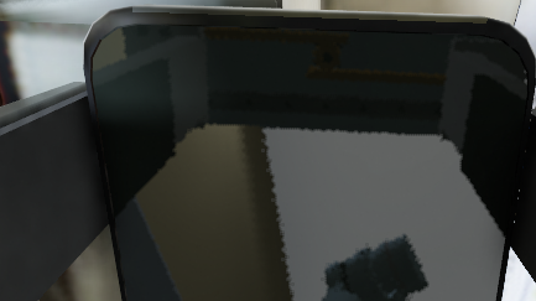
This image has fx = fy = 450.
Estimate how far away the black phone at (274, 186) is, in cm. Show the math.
Actual span: about 8.3 cm
Edge pixels: (102, 186), (519, 186)
Span in pixels = 519 - 102 = 417 px
Depth = focal length * actual span / span in pixels = 450 * 8.3 / 417 = 9.0 cm
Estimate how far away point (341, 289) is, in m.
0.097
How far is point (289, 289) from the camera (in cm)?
9.7
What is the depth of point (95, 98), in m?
0.083
